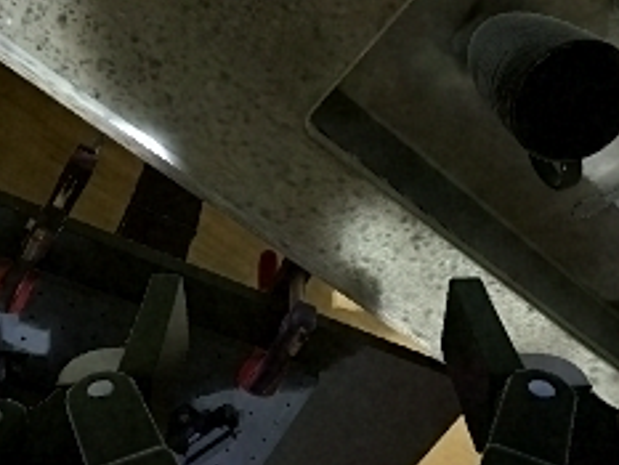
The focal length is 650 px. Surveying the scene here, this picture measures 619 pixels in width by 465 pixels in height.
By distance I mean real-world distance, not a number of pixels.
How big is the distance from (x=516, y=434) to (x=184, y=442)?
49.9cm

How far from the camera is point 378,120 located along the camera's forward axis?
601 millimetres

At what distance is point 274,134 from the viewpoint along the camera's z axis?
1.462 ft

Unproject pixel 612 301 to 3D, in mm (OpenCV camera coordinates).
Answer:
(330, 74, 719)

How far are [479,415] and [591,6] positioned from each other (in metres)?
0.527

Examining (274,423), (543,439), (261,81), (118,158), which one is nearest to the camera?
(543,439)

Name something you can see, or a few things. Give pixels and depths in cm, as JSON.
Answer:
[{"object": "mug-shaped container", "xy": [537, 75], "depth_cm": 55.8}]

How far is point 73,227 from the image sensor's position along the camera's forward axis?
1.638 ft

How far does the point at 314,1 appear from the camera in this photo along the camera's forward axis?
1.309 ft

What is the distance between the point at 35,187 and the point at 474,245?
1166 mm

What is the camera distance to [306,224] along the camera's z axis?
1.591 feet

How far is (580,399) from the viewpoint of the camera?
4.83 inches

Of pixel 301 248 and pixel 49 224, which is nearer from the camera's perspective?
pixel 49 224

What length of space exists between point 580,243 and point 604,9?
237 millimetres

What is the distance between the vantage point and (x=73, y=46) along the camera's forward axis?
0.410m

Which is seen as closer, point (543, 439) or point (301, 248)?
point (543, 439)

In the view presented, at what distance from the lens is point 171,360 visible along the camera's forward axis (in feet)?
0.468

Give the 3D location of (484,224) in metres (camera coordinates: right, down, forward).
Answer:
(0.162, -0.008, 0.605)
